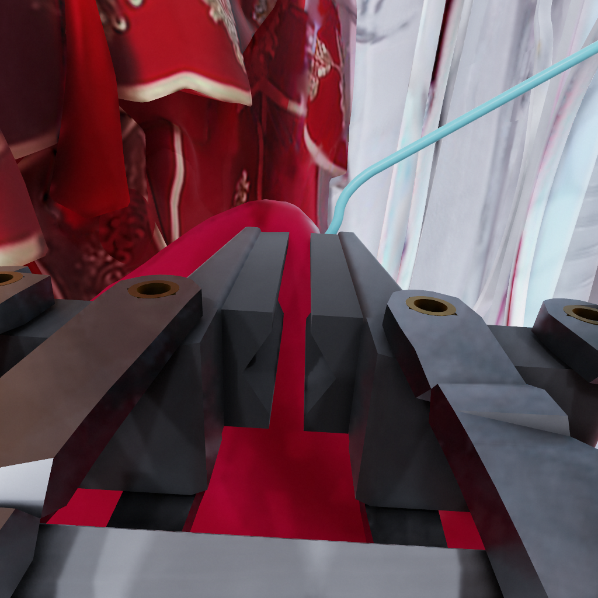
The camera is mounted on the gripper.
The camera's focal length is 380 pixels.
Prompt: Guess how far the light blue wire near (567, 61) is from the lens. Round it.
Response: Approximately 10 cm.

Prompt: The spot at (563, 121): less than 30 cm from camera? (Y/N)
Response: Y.

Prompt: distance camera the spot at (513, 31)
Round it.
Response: 33 cm from the camera.

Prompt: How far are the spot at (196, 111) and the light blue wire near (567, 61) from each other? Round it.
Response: About 24 cm apart.

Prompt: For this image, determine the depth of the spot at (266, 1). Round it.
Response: It's roughly 28 cm from the lens.

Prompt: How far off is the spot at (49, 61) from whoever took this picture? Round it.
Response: Roughly 18 cm from the viewpoint.

